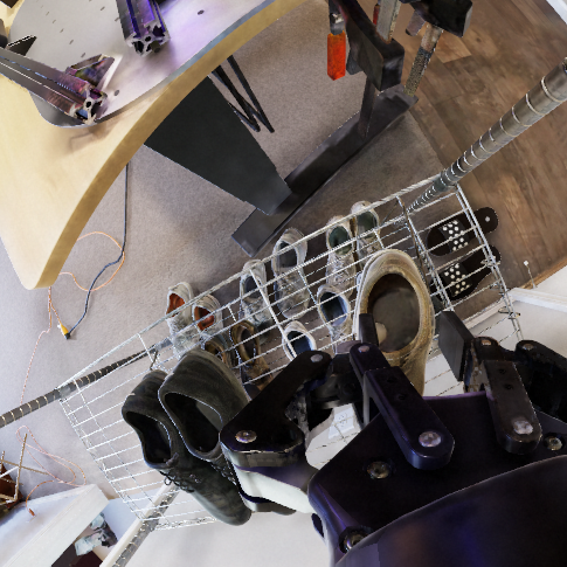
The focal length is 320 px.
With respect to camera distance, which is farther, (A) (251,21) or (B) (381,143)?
(B) (381,143)

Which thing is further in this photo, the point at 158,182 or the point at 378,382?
the point at 158,182

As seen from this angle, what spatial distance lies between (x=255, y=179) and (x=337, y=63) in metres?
0.32

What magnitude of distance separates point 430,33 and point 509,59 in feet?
3.74

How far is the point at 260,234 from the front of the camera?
866 mm

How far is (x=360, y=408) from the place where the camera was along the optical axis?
4.51 inches

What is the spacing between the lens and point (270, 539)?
1.491ft

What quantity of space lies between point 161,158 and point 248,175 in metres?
0.76

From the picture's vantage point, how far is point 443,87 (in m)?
0.90

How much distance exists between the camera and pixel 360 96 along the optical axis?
3.133 feet

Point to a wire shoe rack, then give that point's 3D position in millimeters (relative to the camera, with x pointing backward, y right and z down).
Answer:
(554, 85), at (-122, 167, -136)

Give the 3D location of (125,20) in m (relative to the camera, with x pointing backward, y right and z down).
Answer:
(-0.150, -0.121, -0.179)

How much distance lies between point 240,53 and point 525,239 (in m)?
1.30

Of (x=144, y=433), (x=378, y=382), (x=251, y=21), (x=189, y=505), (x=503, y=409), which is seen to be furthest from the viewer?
(x=189, y=505)

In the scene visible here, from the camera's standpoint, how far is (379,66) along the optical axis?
0.674ft

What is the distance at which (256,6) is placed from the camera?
157mm

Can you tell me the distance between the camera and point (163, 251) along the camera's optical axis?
3.730 ft

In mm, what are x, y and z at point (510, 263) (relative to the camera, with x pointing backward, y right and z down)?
(-890, 775, -77)
